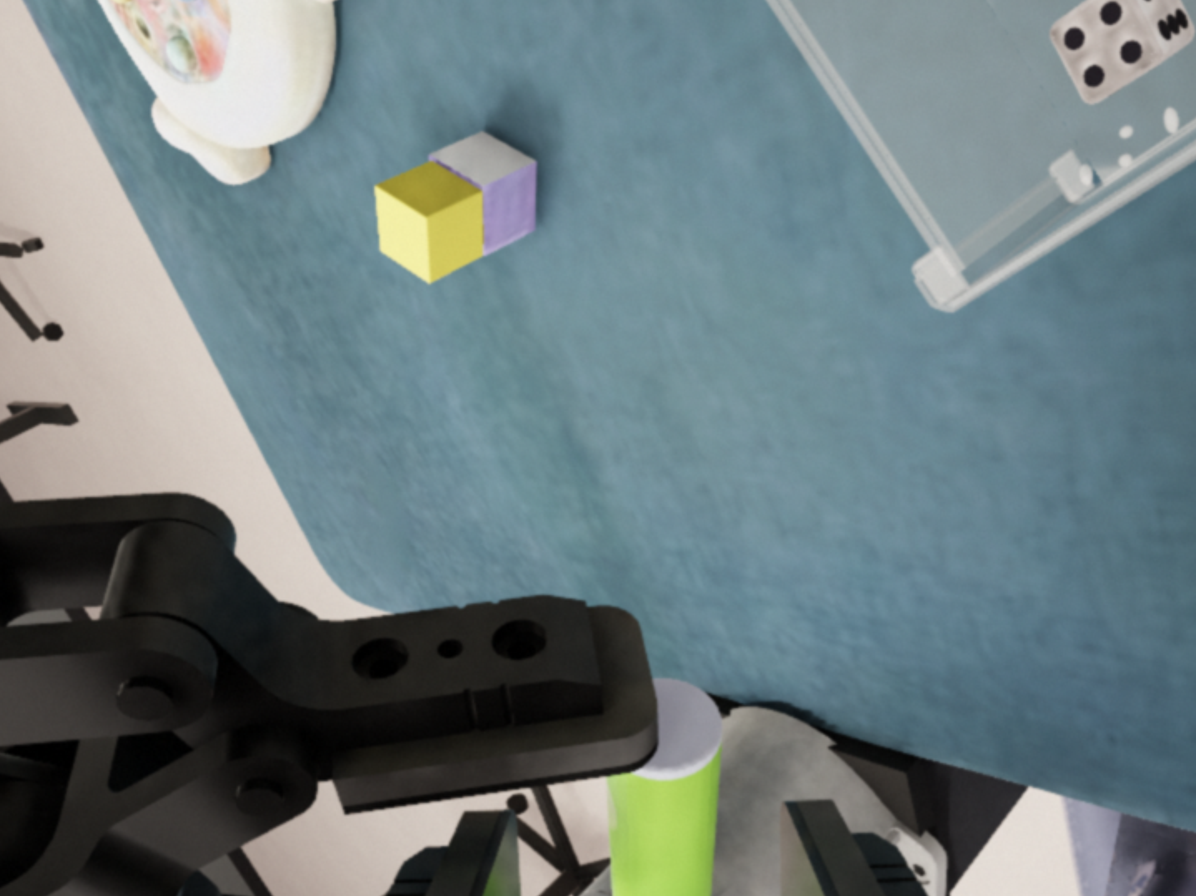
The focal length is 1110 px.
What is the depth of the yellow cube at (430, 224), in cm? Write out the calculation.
Real size ≈ 5.4 cm
Edge pixels: (426, 163), (435, 279)
Size in the image = √((435 - 426)² + (279 - 163)²) = 116 px
Depth = focal length · real size / size in the image = 1110 · 5.4 / 116 = 51.7 cm
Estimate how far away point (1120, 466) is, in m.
0.405
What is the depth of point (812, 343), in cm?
47.1
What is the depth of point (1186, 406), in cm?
37.6
